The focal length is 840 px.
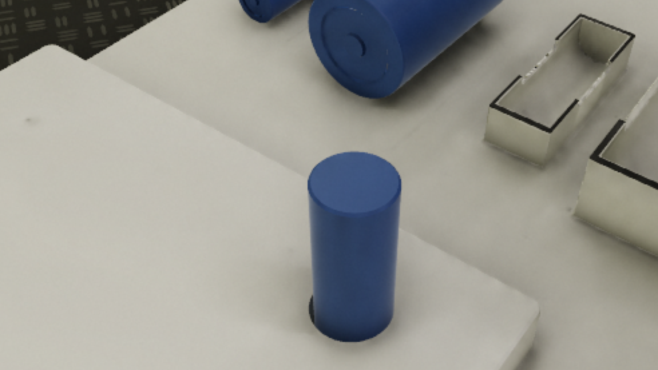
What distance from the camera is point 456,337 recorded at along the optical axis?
0.529 feet

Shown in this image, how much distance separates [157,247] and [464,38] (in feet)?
0.407

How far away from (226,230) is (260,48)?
0.086m

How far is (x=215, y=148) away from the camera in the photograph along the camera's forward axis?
0.201 meters

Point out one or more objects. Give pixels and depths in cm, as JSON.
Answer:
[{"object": "blue peg", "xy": [369, 229], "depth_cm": 13.9}, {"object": "large blue cylinder", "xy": [371, 39], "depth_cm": 22.0}]

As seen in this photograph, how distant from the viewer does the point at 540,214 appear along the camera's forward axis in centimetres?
20.2

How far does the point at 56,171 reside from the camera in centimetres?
19.7

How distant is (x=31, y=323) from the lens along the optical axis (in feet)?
0.546

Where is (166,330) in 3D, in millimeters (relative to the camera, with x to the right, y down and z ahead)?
(-31, 28, 164)

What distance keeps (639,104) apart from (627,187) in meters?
0.032

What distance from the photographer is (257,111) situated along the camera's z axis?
0.761ft

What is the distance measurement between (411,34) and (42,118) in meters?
0.094

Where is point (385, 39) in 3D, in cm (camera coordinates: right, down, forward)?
(1.5, -3.8, 21.6)

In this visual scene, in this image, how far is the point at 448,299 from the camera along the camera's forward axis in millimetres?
168

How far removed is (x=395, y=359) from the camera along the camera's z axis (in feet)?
0.518
